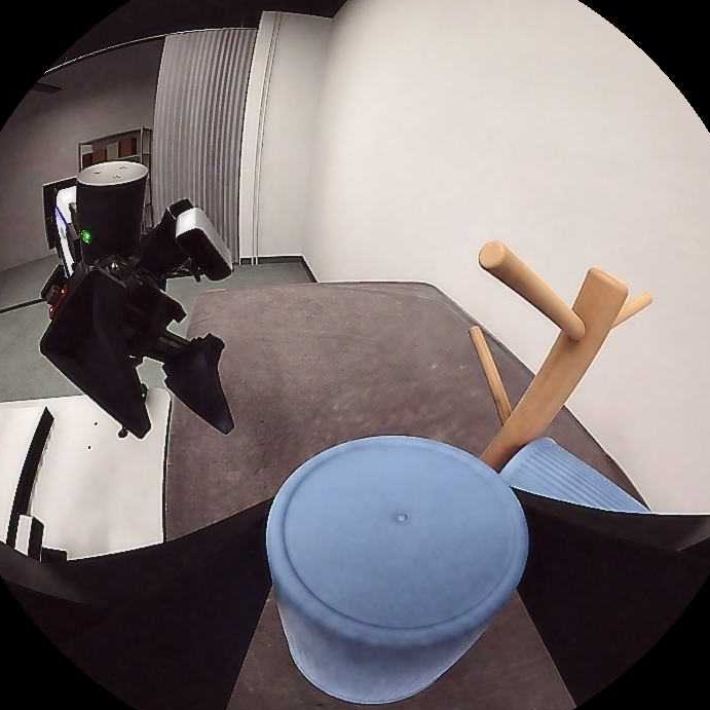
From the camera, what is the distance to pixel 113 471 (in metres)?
0.29

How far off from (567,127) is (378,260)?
104.7cm

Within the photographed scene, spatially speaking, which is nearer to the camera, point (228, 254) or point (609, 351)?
point (228, 254)

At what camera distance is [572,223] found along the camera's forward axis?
45.4cm

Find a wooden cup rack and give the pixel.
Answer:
(598, 311)

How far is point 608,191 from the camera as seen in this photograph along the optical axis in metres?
0.35

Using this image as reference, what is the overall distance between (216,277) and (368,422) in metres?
0.32

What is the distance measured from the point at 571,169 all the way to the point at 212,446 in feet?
2.84

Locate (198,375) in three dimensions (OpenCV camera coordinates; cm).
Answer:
(-12.4, 1.6, 20.6)

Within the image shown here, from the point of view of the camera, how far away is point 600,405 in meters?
0.45

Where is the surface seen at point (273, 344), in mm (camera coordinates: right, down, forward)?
(-165, -21, 571)

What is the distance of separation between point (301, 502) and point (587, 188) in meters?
0.71

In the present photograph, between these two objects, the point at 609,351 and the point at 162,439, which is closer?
the point at 162,439

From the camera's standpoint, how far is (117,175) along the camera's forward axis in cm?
13.1

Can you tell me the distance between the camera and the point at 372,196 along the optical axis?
1321 mm

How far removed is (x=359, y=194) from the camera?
1466 mm

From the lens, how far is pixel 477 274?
772 millimetres

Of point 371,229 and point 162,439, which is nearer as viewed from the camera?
point 162,439
